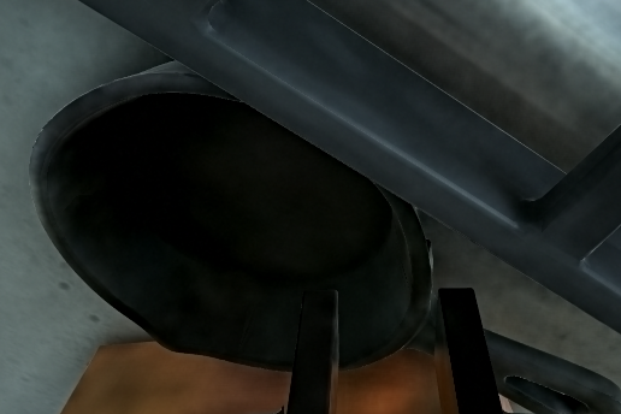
<question>Looking at this frame, how far are the fingertips from the spot at pixel (x=603, y=3)?</question>
<answer>Close to 0.077 m.</answer>
<question>In this image, is the spot at pixel (x=40, y=95) less than 0.22 m from the tips of the fingers? Answer yes or no.</question>
<answer>Yes.</answer>
<question>In which direction and by how much should the end effector translate sideways to align with the spot at pixel (x=21, y=42)?</question>
<answer>About 0.090 m left.</answer>
<question>If the hand keeps moving straight where it points, how far until the fingertips are level with the spot at pixel (x=21, y=42)?</question>
<answer>About 0.047 m along the axis.</answer>
